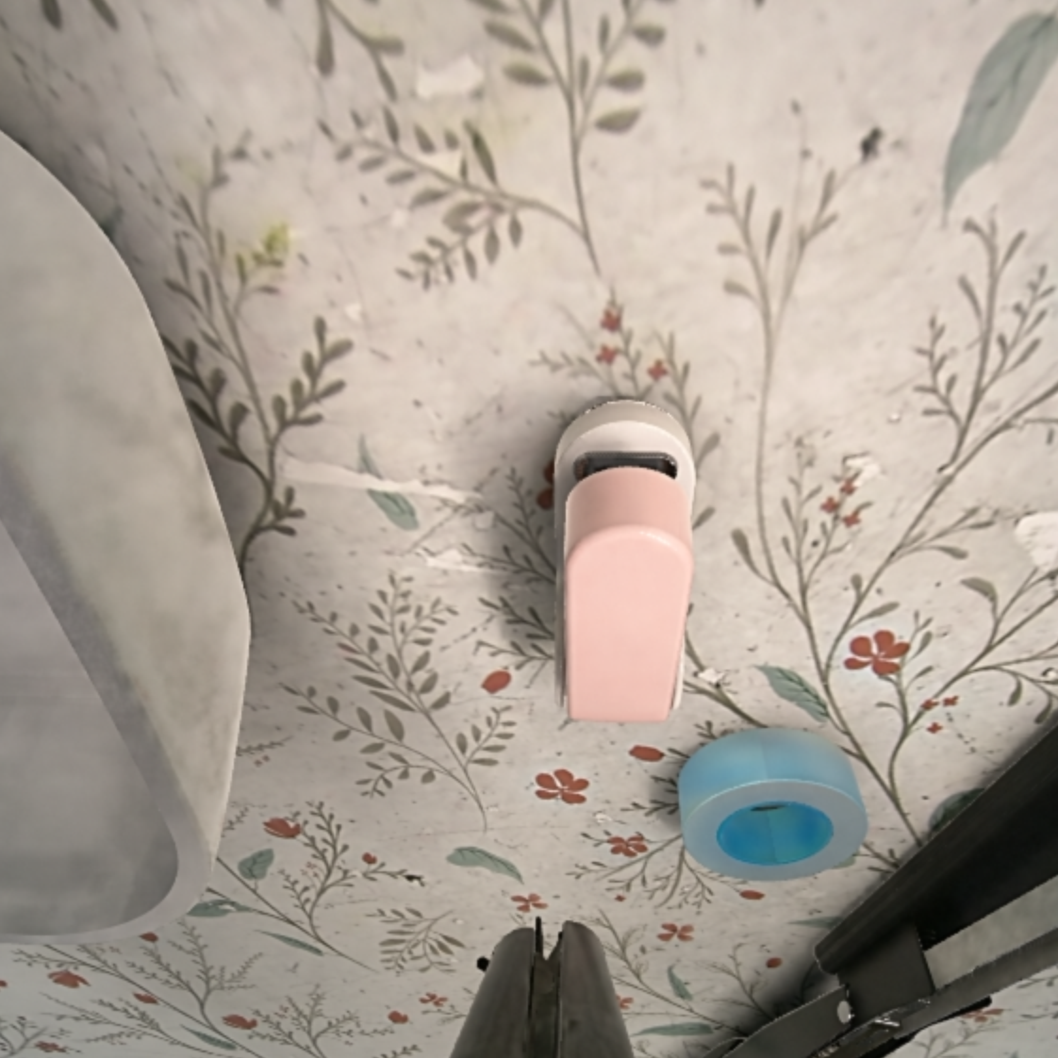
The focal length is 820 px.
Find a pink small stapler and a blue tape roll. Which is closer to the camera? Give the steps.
Pink small stapler: pixel (642, 615), depth ≈ 14.1 cm
Blue tape roll: pixel (770, 777), depth ≈ 20.6 cm
Comparison: 14.1 < 20.6
Closer: pink small stapler
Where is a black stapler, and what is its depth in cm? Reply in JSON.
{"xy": [913, 942], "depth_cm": 25.2}
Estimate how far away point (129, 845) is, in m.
0.184
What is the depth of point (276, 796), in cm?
25.3
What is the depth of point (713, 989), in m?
0.322
